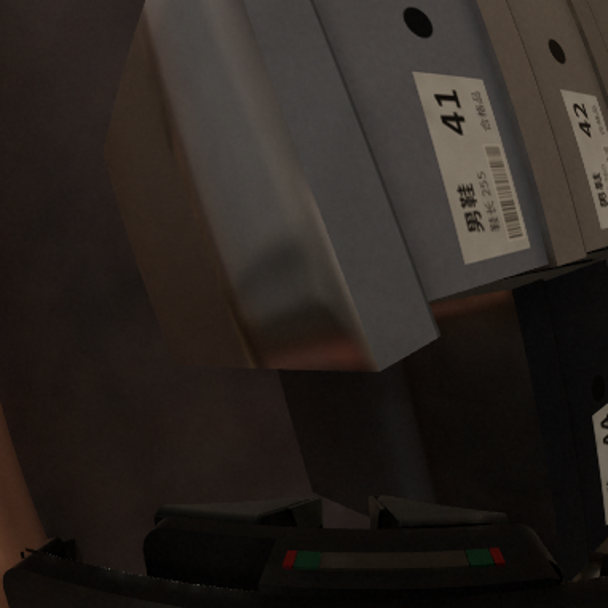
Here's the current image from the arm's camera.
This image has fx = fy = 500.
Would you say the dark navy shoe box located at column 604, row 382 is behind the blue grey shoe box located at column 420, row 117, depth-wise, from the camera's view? yes
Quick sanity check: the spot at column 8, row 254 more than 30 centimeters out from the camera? yes
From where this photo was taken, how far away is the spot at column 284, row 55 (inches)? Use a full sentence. Looking through the camera, the spot at column 284, row 55 is about 6.3 inches away.
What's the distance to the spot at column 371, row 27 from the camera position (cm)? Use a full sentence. Looking through the camera, the spot at column 371, row 27 is about 18.2 centimeters away.
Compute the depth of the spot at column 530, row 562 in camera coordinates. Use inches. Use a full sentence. Looking through the camera, the spot at column 530, row 562 is about 2.5 inches away.
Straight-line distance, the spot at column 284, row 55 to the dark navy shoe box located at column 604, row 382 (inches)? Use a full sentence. The distance separating the spot at column 284, row 55 and the dark navy shoe box located at column 604, row 382 is roughly 10.7 inches.
